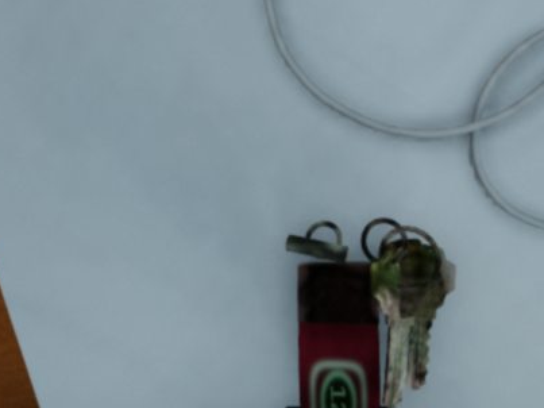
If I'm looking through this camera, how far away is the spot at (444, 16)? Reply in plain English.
Around 173 mm.
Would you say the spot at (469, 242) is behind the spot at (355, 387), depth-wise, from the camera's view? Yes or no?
Yes
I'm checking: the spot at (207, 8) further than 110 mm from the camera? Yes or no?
Yes
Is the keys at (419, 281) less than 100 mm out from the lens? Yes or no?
No
